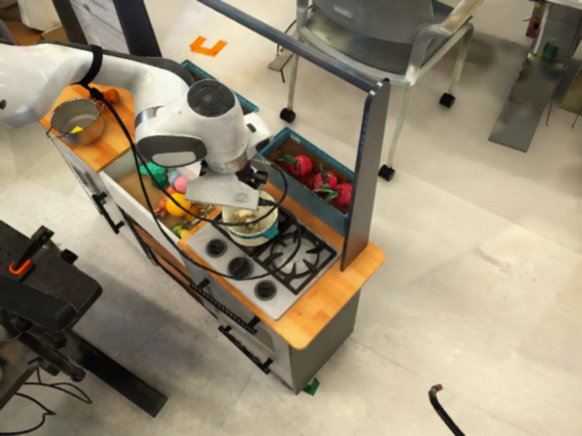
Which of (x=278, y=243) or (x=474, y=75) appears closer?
(x=278, y=243)

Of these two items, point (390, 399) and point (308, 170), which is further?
point (390, 399)

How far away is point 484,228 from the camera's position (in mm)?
1847

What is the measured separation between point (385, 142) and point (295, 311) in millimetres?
1176

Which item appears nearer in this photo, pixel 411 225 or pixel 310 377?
pixel 310 377

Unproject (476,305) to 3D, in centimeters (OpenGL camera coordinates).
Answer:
(62.0, -29.3, -168.9)

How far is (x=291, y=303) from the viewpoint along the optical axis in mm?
1089

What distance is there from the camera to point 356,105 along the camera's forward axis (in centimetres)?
220.0

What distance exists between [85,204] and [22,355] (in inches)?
44.47

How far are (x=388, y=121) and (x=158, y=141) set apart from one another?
1.525 meters

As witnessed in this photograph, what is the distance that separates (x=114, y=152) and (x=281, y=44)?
2.330 feet

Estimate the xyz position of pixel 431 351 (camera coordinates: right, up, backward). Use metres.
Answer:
(0.447, -0.427, -1.612)

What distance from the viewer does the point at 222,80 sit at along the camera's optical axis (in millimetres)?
2317

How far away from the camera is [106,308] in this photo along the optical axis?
1.735 meters

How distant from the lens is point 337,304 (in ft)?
3.607

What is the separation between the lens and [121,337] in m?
1.677

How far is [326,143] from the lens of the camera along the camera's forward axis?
2093 millimetres
